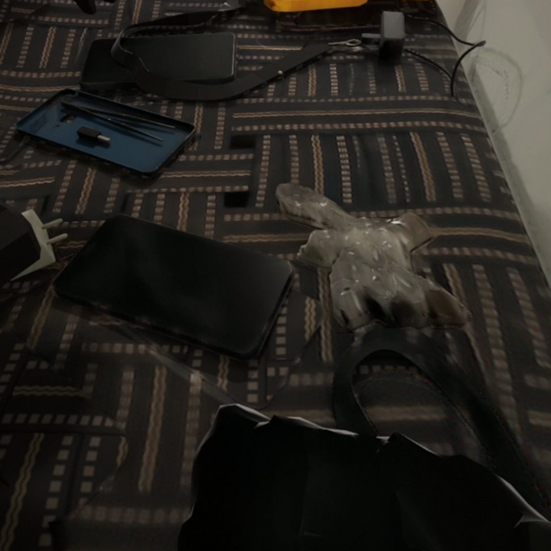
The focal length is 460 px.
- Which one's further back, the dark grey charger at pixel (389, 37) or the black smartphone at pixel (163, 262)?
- the dark grey charger
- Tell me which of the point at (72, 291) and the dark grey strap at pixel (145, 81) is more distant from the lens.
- the dark grey strap at pixel (145, 81)
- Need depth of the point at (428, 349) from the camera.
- ~29.6 centimeters
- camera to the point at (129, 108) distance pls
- ~47.5 centimeters
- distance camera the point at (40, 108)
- ~48.0 centimeters
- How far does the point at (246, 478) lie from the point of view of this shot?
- ~21.4 centimeters
